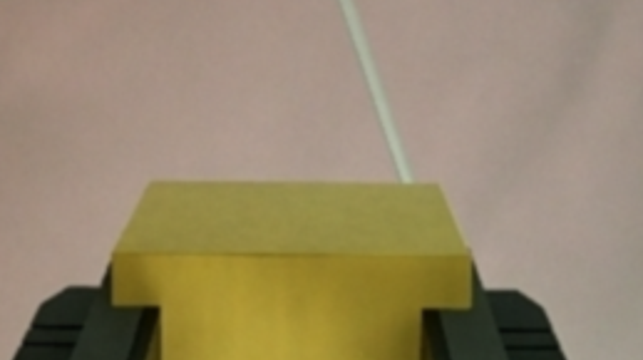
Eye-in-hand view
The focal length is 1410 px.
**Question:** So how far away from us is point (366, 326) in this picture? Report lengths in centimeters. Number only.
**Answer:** 13.5

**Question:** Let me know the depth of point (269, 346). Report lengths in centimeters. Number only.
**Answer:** 13.6

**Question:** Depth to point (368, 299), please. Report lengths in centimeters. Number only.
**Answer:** 13.5

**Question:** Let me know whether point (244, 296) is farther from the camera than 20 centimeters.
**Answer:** no

